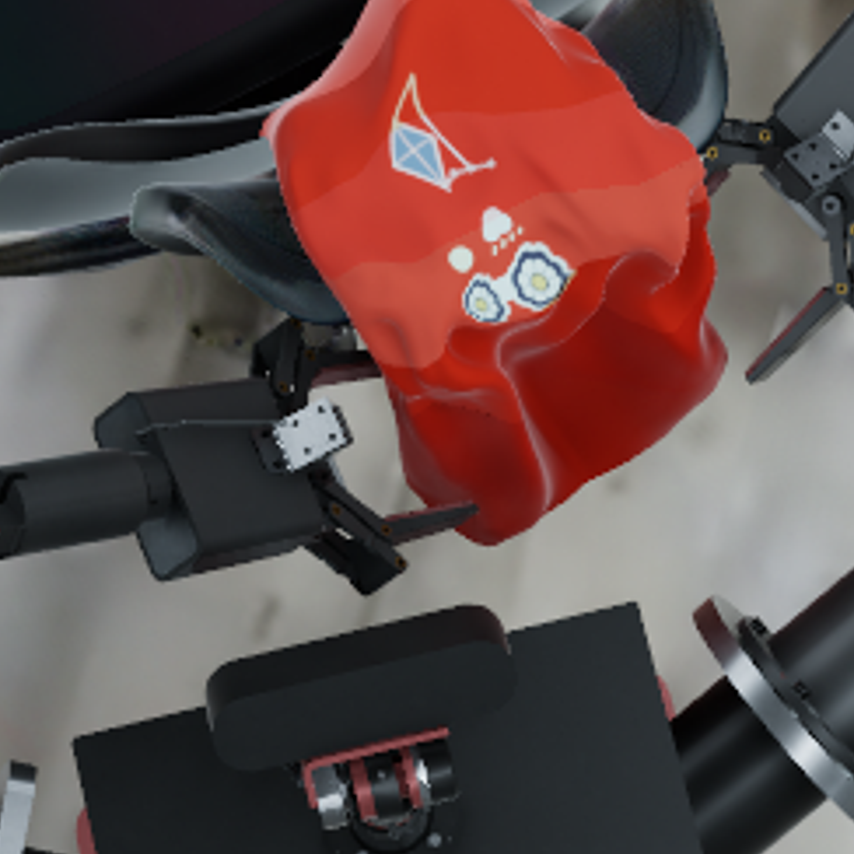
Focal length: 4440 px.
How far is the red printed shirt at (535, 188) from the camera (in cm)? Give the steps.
Physical size ≈ 19.7 cm
Edge pixels: (371, 353), (629, 95)
Size in pixels = √((629 − 371)² + (353 − 95)²) = 365 px
Distance from the camera = focal length × physical size ÷ size in pixels = 4440 × 19.7 ÷ 365 = 239.6 cm
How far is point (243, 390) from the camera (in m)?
2.357
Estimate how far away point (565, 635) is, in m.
2.388
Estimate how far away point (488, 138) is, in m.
2.386
